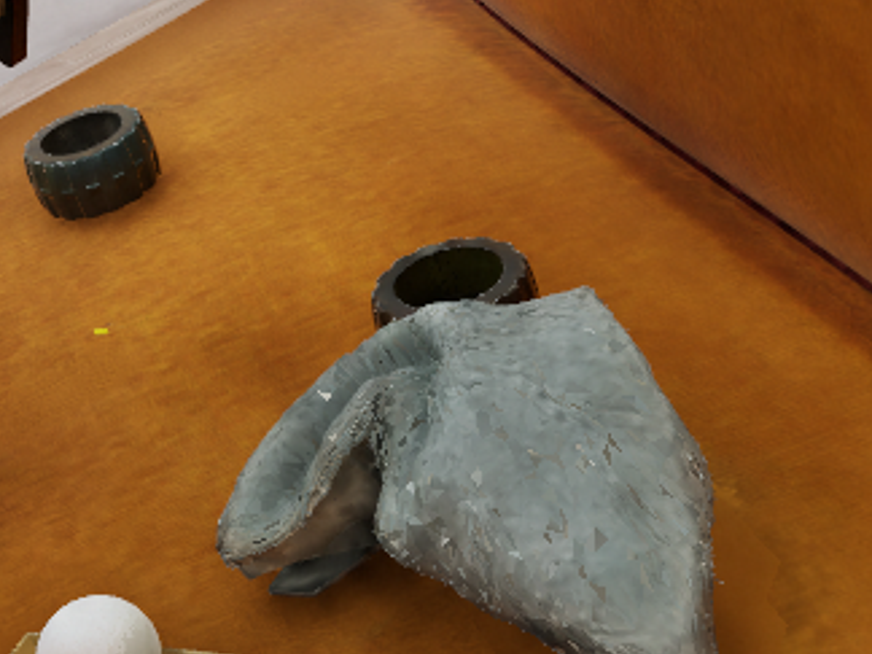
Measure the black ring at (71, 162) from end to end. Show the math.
Real span ≈ 6.0 cm
Edges: (32, 186), (153, 138)
Span in pixels = √((153 - 32)² + (186 - 138)²) = 130 px
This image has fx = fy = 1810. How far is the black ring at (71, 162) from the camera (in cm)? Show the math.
Distance = focal length · real span / span in pixels = 1810 · 6.0 / 130 = 83.5 cm
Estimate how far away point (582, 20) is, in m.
0.761
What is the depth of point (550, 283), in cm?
70.0
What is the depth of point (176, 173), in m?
0.854
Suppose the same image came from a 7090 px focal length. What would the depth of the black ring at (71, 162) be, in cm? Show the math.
Distance = focal length · real span / span in pixels = 7090 · 6.0 / 130 = 327.2 cm
